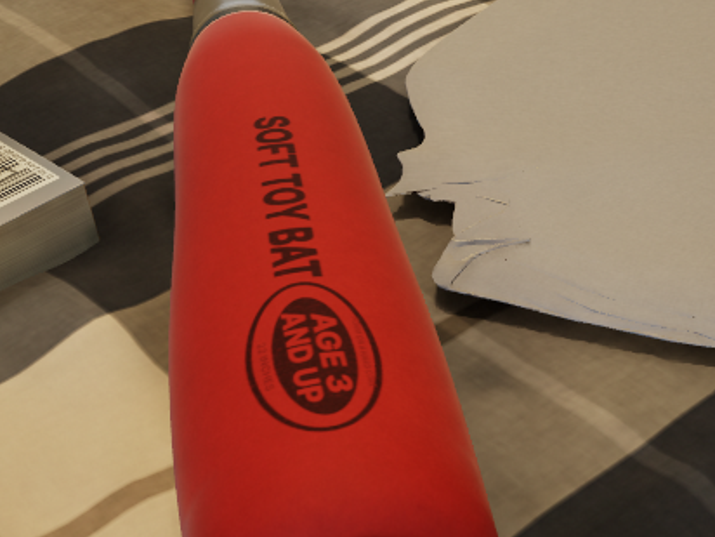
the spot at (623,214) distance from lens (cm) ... 53.3
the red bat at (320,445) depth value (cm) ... 37.5
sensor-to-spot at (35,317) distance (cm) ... 52.3
